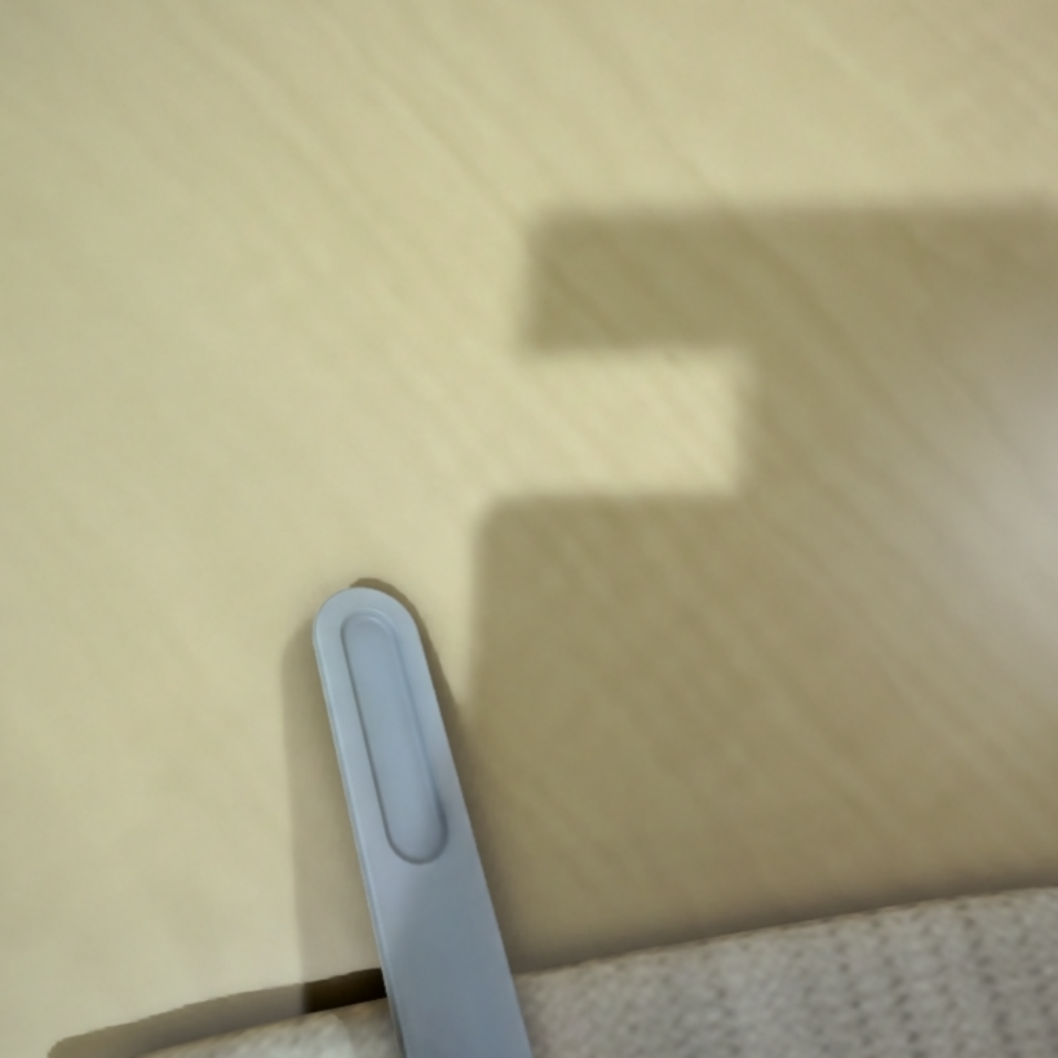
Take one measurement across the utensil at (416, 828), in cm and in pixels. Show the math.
Actual size ≈ 1.9 cm
Opposite edges: (355, 845), (468, 815)
Size in pixels = √((468 − 355)² + (845 − 815)²) = 117 px
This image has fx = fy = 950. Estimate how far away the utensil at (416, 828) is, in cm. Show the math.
Depth = focal length × actual size ÷ size in pixels = 950 × 1.9 ÷ 117 = 15.4 cm
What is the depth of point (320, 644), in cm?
15.5
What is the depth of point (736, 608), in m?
0.169
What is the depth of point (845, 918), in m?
0.148
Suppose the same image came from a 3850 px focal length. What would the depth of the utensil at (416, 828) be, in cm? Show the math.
Depth = focal length × actual size ÷ size in pixels = 3850 × 1.9 ÷ 117 = 62.5 cm
